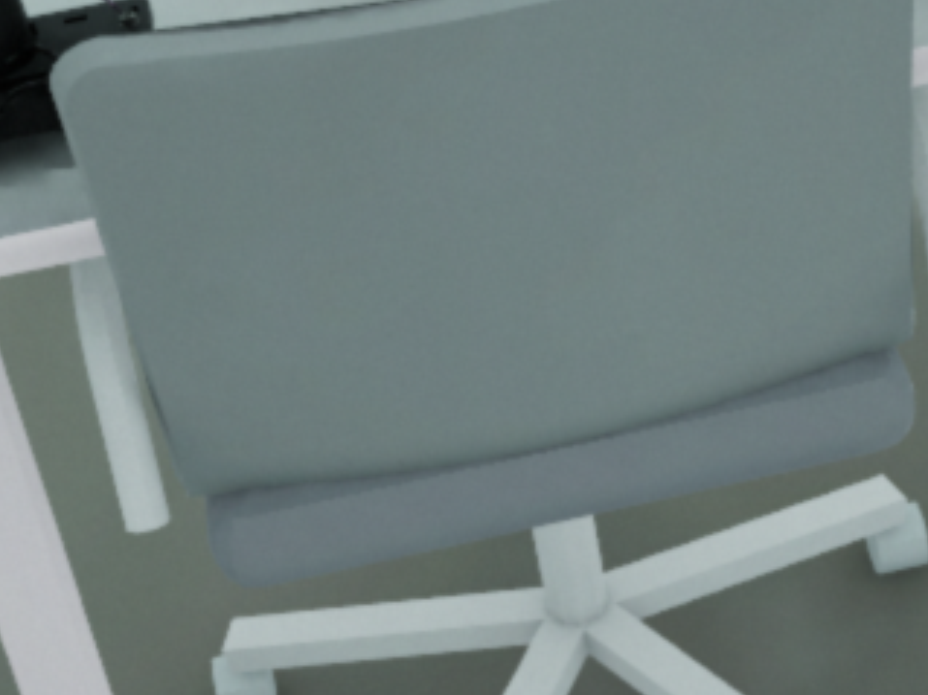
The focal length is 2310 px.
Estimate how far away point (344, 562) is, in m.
1.47
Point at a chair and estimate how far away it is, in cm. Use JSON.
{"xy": [469, 362], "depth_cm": 138.4}
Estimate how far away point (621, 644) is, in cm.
179.8
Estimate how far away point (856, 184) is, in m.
1.36
